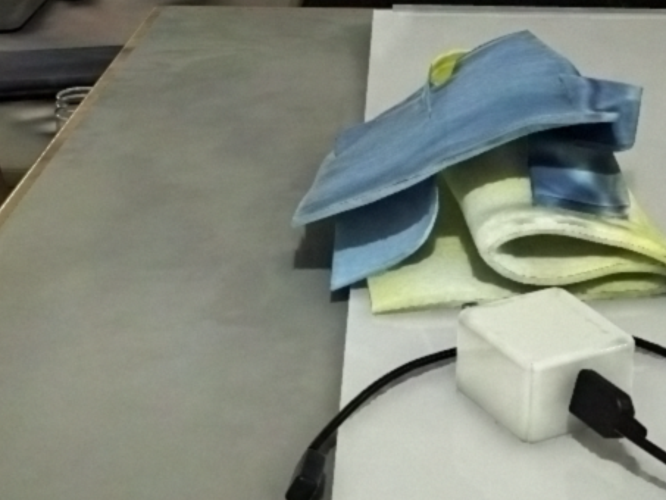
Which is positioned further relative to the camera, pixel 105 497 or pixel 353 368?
pixel 353 368

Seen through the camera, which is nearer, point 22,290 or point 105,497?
point 105,497

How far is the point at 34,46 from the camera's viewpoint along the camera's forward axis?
82.77 inches

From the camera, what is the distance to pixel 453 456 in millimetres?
460

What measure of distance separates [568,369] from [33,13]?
1.91 metres

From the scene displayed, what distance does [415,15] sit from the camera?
3.120 feet

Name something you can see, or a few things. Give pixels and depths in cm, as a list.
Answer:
- blue cloth (387,149): 63.5 cm

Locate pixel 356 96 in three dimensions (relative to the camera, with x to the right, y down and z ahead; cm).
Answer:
(1.3, -8.6, 82.7)

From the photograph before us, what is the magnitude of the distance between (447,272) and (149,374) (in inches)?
4.86

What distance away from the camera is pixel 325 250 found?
0.62m

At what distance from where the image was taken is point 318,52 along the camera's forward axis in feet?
3.00

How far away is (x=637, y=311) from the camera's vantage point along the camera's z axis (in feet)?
1.83

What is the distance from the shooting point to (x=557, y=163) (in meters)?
0.59

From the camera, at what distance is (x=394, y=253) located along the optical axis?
1.882ft

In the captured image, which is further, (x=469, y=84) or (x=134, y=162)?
(x=134, y=162)

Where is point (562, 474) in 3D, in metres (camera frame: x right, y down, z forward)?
(0.069, 0.067, 0.451)

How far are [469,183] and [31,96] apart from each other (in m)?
1.35

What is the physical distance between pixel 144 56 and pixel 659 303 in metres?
0.44
